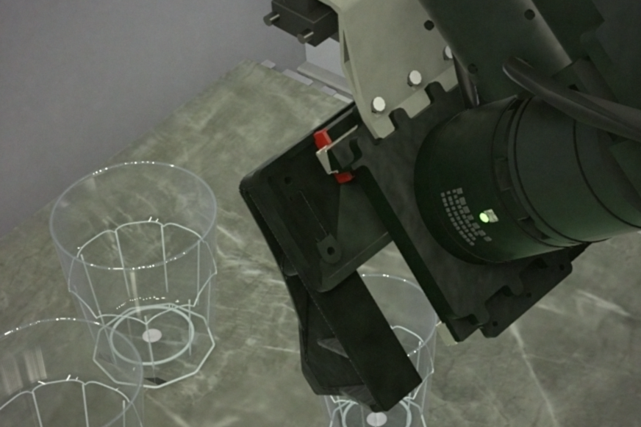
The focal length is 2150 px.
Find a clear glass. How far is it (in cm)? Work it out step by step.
Position in the image: (135, 220)
Opposite edges: (64, 273), (215, 275)
Apparent size = √((215 - 64)² + (275 - 273)²) = 151 px
True size ≈ 7.4 cm
Distance from the camera = focal length · true size / apparent size = 2150 · 7.4 / 151 = 105.4 cm
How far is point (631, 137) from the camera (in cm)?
65.2
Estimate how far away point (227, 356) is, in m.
1.11
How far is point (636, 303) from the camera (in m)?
1.12
